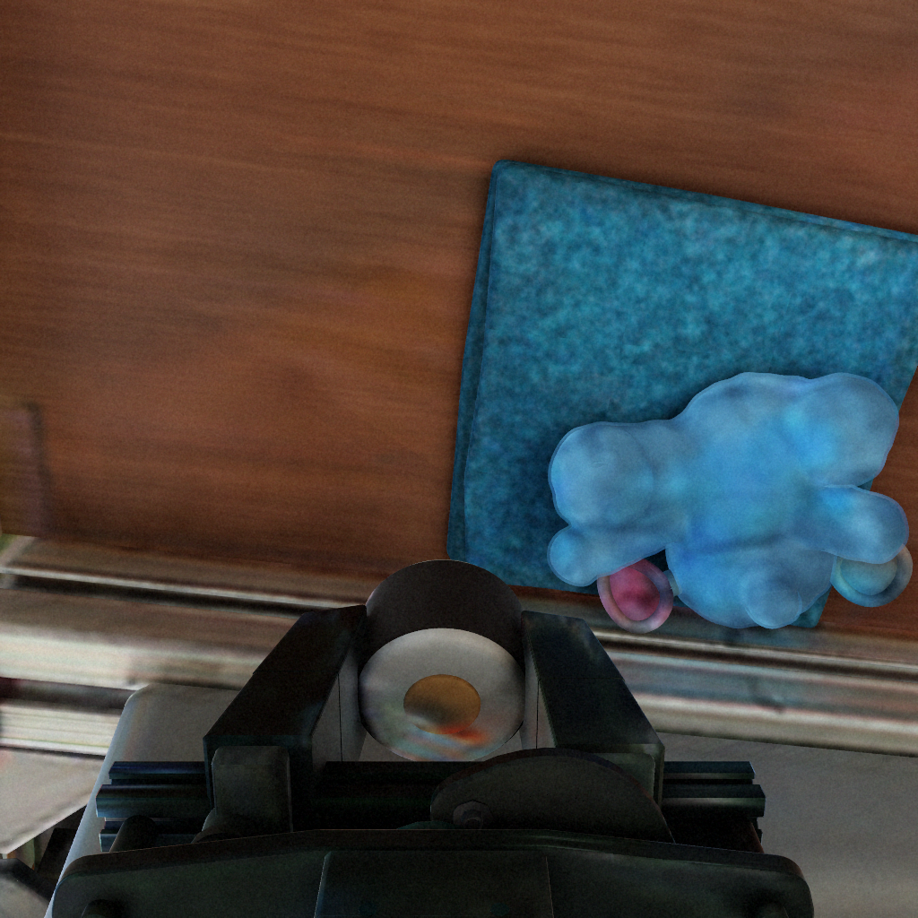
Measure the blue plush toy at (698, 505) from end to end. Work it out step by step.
Real size ≈ 6.7 cm
Opposite edges: (562, 518), (868, 490)
Size in the image = √((868 - 562)² + (518 - 490)²) = 307 px
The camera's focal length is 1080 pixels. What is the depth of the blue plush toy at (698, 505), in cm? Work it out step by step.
Distance = focal length × real size / size in the image = 1080 × 6.7 / 307 = 23.6 cm
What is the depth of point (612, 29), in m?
0.217
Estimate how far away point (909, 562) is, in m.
0.252
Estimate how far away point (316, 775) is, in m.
0.159
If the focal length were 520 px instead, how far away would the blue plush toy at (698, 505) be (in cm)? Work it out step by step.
Distance = focal length × real size / size in the image = 520 × 6.7 / 307 = 11.3 cm
